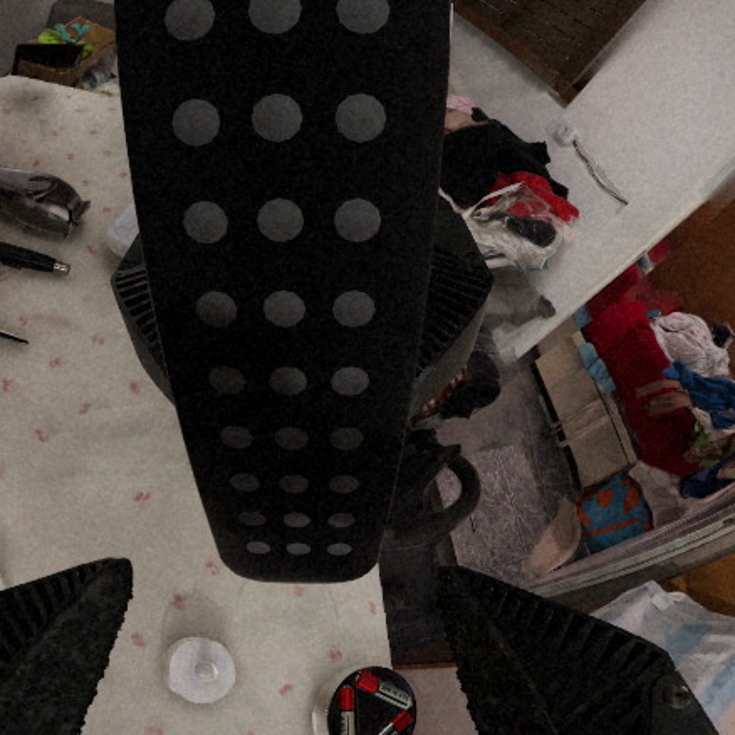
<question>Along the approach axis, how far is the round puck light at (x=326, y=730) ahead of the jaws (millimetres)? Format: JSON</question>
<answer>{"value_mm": 49}</answer>
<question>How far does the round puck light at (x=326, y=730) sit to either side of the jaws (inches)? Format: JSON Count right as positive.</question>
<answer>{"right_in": 0.5}</answer>
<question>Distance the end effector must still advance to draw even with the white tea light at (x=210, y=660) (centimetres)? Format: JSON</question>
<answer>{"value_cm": 6.2}</answer>
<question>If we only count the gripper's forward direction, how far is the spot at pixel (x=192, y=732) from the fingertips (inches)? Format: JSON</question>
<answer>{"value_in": 1.4}</answer>
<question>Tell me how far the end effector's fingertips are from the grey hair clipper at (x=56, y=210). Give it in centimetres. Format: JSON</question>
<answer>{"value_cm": 29.6}</answer>
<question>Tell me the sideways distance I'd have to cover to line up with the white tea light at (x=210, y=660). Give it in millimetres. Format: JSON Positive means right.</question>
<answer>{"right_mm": -48}</answer>
